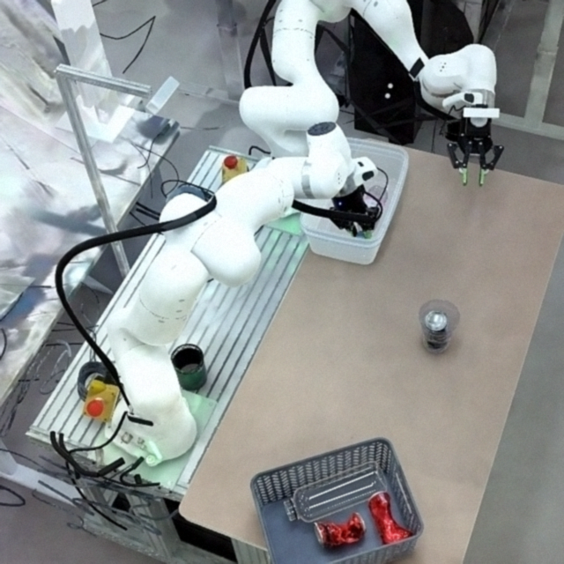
the point at <311, 408> depth (centimeters) = 212
the point at <471, 397> depth (centimeters) = 211
the clear plastic bottle at <358, 486> depth (centimeters) = 192
the crushed red can at <335, 538> depth (centimeters) = 189
the point at <249, 275> depth (centimeters) = 178
